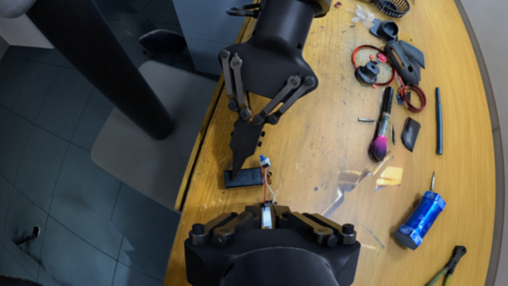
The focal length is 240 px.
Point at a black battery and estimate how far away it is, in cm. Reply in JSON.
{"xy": [248, 177], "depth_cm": 23.6}
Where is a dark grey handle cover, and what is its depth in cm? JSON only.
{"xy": [414, 79], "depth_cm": 30.2}
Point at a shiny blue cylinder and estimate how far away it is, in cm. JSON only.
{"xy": [421, 214], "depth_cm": 22.0}
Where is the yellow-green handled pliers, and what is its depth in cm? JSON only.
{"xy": [460, 250], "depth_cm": 21.4}
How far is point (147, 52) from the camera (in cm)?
124.1
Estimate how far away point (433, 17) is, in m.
0.383
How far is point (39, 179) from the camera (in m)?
1.050
